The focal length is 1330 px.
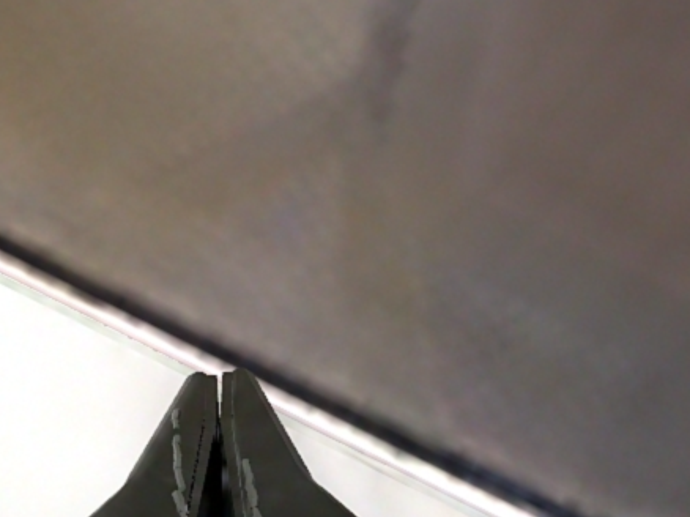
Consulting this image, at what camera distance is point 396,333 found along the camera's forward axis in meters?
0.155

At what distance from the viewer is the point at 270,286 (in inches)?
6.11

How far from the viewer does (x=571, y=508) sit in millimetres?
153

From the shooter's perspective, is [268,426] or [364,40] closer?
[268,426]

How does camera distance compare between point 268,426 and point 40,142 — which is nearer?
point 268,426

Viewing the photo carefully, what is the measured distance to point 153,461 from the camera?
0.366 feet

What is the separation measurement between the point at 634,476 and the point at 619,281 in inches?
0.89

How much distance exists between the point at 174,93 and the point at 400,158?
1.11 inches

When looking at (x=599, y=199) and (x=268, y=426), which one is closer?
(x=268, y=426)

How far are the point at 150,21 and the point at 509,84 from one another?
4.4cm

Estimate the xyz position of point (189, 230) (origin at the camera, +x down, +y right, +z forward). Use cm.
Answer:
(-0.3, -1.8, 15.6)

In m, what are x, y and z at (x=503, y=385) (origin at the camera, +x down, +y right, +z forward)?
(0.015, 0.018, 0.155)

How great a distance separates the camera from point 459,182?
158 millimetres

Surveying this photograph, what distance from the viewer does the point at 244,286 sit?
6.10 inches

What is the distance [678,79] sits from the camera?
0.532 feet

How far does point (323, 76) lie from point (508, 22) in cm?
2.3

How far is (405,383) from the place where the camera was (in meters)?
0.154

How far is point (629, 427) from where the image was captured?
0.507 feet

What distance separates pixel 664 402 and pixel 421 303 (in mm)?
30

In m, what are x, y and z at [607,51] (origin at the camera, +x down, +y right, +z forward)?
(-0.025, 0.032, 0.162)
